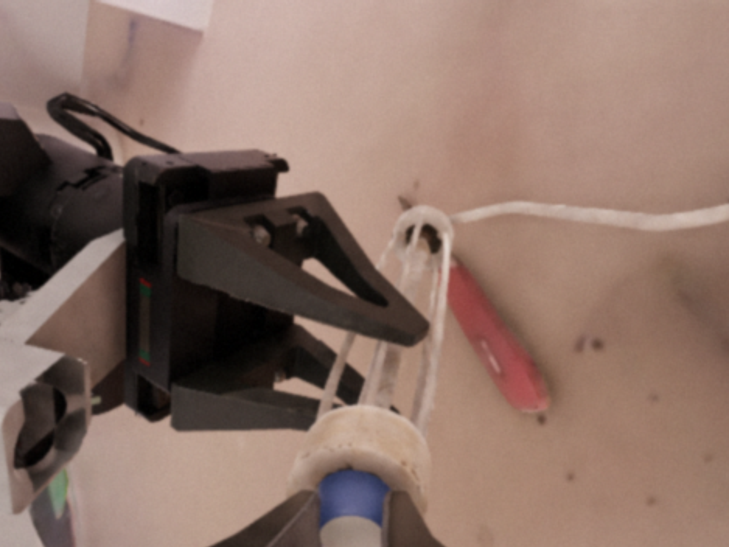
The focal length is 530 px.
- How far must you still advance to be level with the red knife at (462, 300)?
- 282mm
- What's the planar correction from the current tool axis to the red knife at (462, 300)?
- 52mm right; 19mm down
